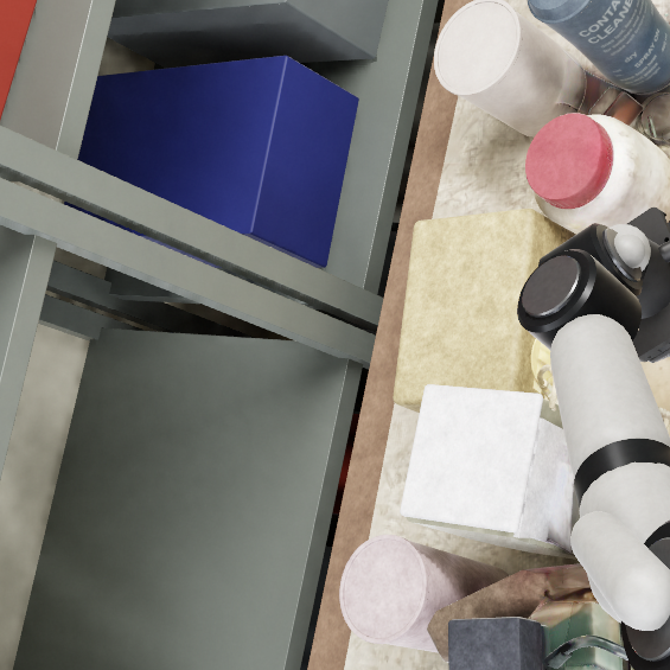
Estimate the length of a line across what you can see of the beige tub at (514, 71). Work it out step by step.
Real span ≈ 8.9 cm
Edge pixels: (479, 107), (540, 30)
Apparent span = √((540 − 479)² + (107 − 30)²) = 98 px
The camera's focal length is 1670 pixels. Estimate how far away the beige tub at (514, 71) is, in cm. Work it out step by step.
Depth = focal length × real span ÷ apparent span = 1670 × 8.9 ÷ 98 = 151.7 cm
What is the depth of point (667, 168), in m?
1.467
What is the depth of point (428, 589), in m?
1.360
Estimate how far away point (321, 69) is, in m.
1.839
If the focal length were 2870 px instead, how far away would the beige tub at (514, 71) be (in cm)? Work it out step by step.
Depth = focal length × real span ÷ apparent span = 2870 × 8.9 ÷ 98 = 260.6 cm
